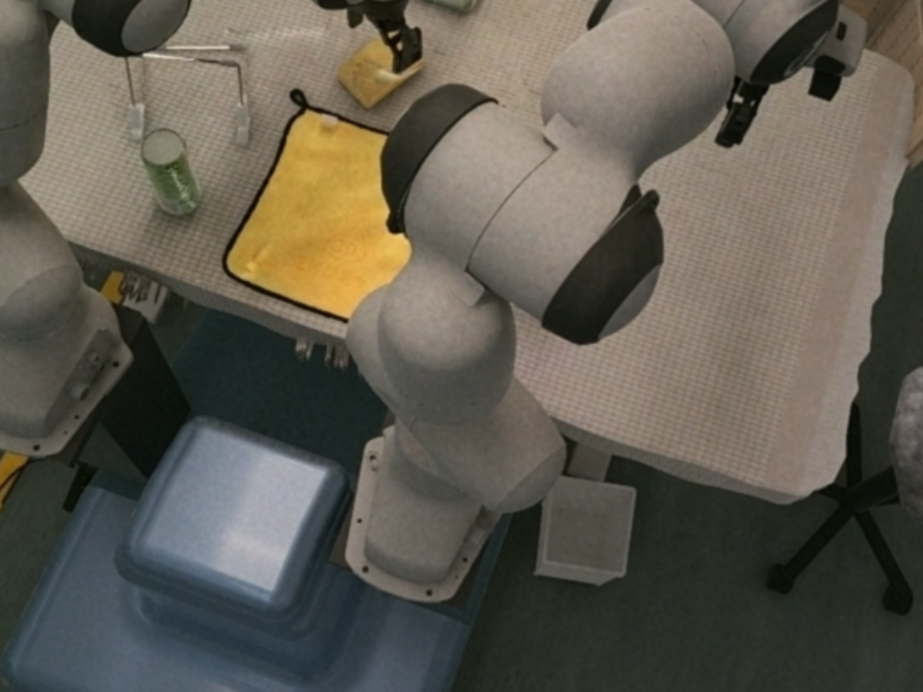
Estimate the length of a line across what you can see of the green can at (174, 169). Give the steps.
Physical span ≈ 5.6 cm
Opposite edges: (149, 178), (191, 164)
Span in pixels = sqrt((191 - 149)^2 + (178 - 164)^2) = 44 px
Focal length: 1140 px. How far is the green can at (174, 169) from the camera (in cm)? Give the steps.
Depth = focal length * physical span / span in pixels = 1140 * 5.6 / 44 = 145.1 cm
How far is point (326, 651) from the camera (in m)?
1.684
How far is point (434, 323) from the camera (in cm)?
80.0
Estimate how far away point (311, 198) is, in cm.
153.4
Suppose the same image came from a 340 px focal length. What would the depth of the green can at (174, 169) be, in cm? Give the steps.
Depth = focal length * physical span / span in pixels = 340 * 5.6 / 44 = 43.3 cm
